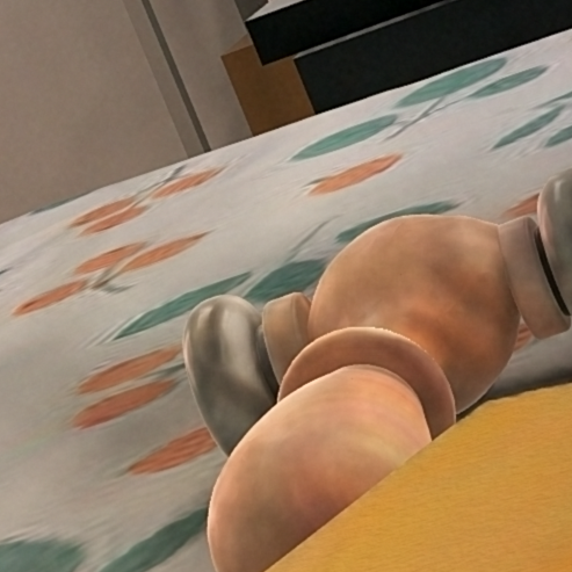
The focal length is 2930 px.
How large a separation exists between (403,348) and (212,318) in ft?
0.185

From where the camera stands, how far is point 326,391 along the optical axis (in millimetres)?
414

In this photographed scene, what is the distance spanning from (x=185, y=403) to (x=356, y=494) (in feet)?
0.636

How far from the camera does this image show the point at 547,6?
3.303 feet

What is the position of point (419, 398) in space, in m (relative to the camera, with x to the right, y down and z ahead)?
(0.020, 0.017, 0.443)

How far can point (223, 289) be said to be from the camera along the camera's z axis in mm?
675

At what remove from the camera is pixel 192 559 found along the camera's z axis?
1.550 feet

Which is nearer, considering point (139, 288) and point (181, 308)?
point (181, 308)

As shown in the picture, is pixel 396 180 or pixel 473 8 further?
pixel 473 8

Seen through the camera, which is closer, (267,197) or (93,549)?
(93,549)

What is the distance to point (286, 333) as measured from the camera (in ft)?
1.595

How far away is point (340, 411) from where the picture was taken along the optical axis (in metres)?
0.404

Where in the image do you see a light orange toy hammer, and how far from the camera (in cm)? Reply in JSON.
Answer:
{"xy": [389, 317], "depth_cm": 47.0}

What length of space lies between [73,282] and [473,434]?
405 mm

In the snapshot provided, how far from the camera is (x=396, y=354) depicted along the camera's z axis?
17.38 inches

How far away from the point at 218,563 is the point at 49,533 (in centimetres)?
13.2

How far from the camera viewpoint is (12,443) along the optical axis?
60.7 cm

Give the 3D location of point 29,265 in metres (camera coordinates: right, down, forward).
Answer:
(-0.072, -0.006, 0.818)
